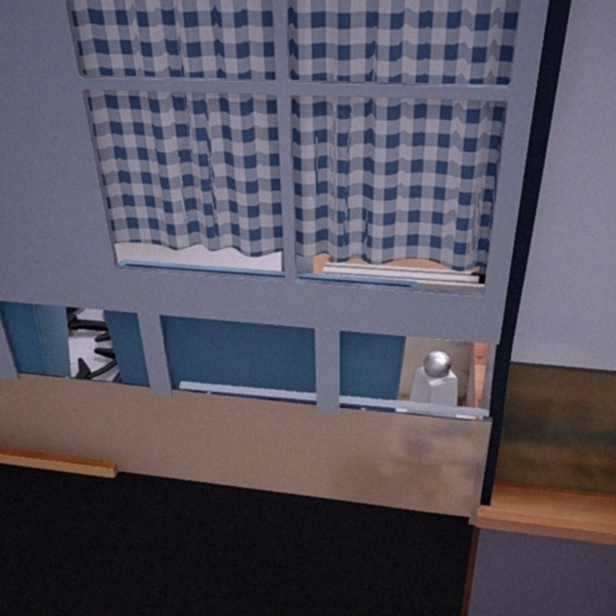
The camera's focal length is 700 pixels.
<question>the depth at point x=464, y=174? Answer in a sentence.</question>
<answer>Point x=464, y=174 lies at roughly 0.45 m from the camera.</answer>
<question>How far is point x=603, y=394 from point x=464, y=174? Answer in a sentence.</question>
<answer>The straight-line distance between point x=603, y=394 and point x=464, y=174 is 0.22 m.</answer>
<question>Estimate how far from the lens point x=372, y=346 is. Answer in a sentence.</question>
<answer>The estimated depth of point x=372, y=346 from the camera is 0.52 m.</answer>
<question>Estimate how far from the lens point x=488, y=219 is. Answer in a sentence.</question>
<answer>From the viewpoint of this photo, point x=488, y=219 is 0.47 m away.</answer>
